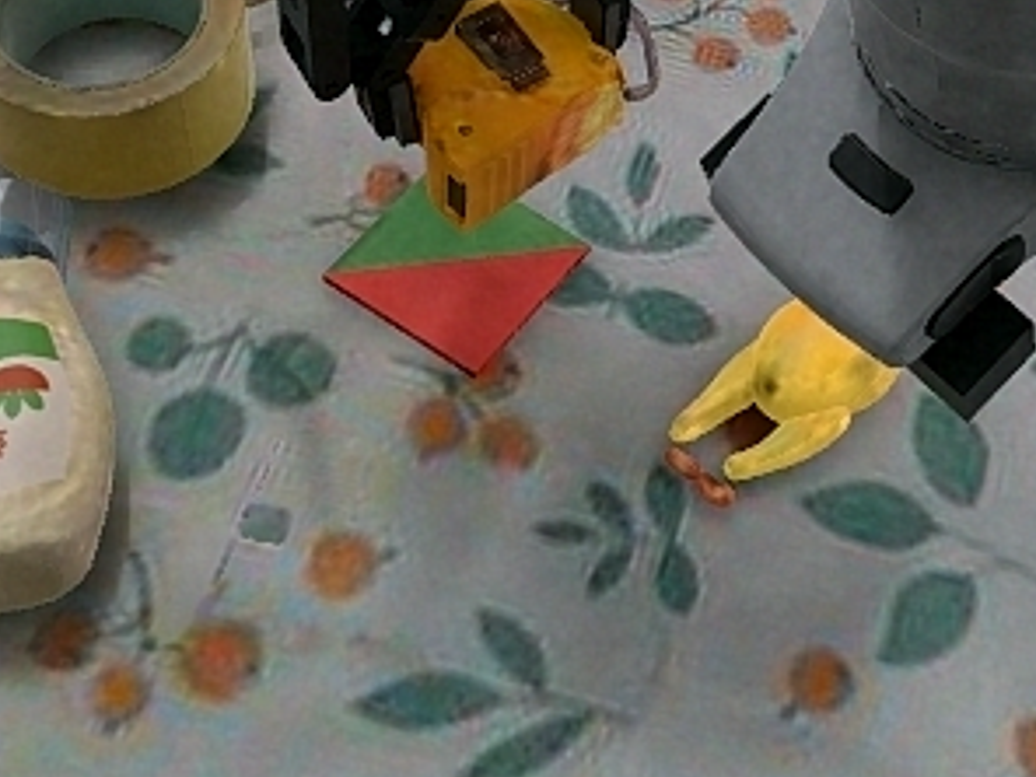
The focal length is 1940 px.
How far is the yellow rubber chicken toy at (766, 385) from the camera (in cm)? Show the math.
True size ≈ 4.6 cm
Opposite edges: (735, 354), (825, 444)
Size in pixels = √((825 − 735)² + (444 − 354)²) = 127 px
Distance = focal length × true size / size in pixels = 1940 × 4.6 / 127 = 70.3 cm
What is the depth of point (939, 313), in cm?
44.2
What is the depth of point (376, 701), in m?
0.63
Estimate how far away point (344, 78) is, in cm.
59.7
